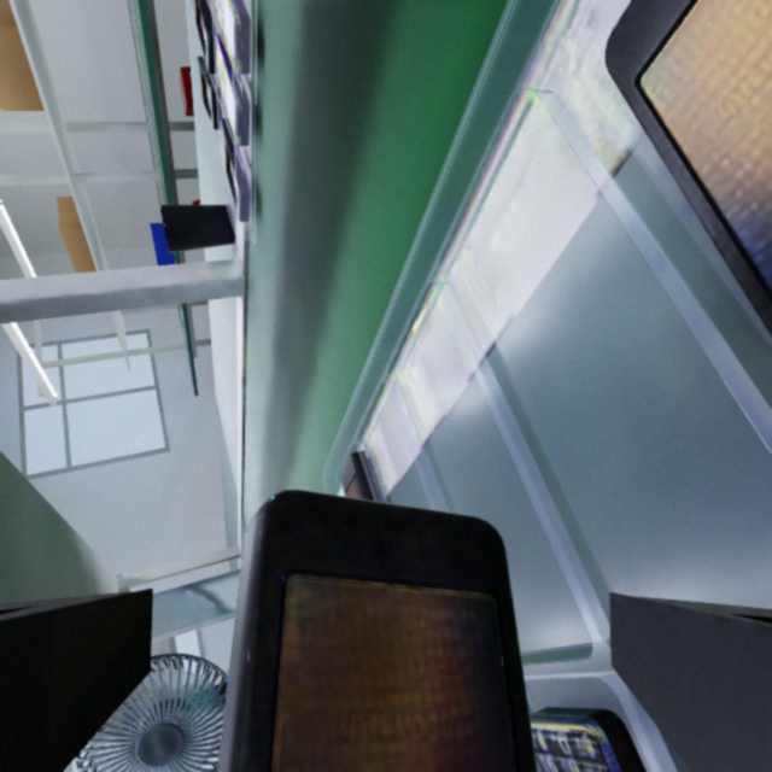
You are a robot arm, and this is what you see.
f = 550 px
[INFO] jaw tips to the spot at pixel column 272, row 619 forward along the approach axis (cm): 1
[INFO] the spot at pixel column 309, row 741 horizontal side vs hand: left
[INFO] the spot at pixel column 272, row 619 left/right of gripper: left
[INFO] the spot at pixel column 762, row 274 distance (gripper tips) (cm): 10
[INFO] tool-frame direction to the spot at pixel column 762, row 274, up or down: up
